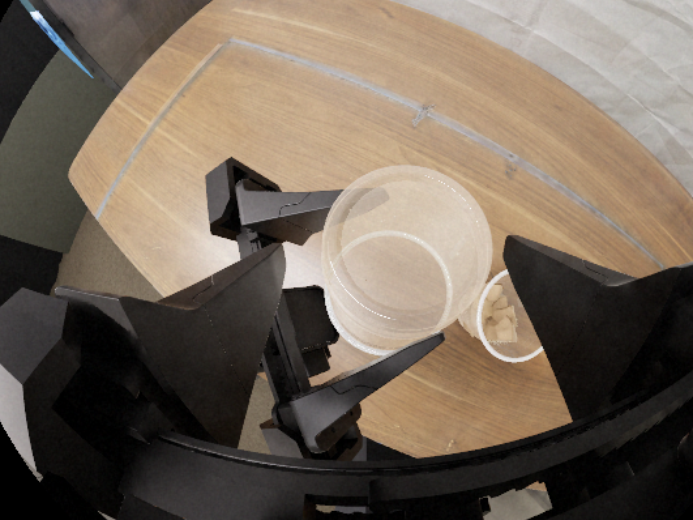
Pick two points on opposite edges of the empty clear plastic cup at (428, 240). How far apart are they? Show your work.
True size ≈ 6.1 cm
Endpoints: (325, 286), (485, 216)
Size in pixels = √((485 - 325)² + (286 - 216)²) = 175 px
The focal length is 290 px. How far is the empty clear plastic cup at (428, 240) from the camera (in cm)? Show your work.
Depth = focal length × true size / size in pixels = 290 × 6.1 / 175 = 10.1 cm
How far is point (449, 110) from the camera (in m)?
0.45
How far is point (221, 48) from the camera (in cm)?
48.7
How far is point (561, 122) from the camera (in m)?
0.46
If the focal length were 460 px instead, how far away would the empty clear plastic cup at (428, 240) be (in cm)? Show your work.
Depth = focal length × true size / size in pixels = 460 × 6.1 / 175 = 16.0 cm
